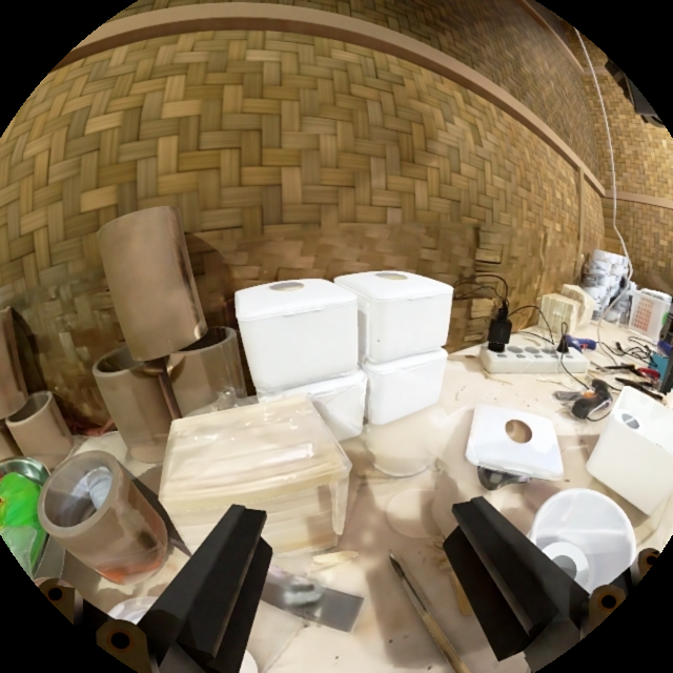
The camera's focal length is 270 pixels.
The range from the camera to the white box lid located at (x=490, y=420) is 0.28 m.
Looking through the camera, the short hollow cylinder located at (x=130, y=521) is about 0.12 m away.
For point (x=158, y=291) versus point (x=206, y=380), closer to the camera is point (x=158, y=291).
Of point (x=257, y=330) and point (x=382, y=343), the one in front from the camera's view is point (x=257, y=330).
Measured point to point, the short hollow cylinder located at (x=130, y=521) and point (x=114, y=380) are 0.14 m apart.
Of point (x=408, y=591) and point (x=229, y=362), the one farther from the camera is point (x=229, y=362).
distance from point (x=382, y=343) to the white box lid located at (x=490, y=420) is roughly 0.17 m
The estimated distance from point (x=206, y=380) to point (x=229, y=362) is 0.03 m.
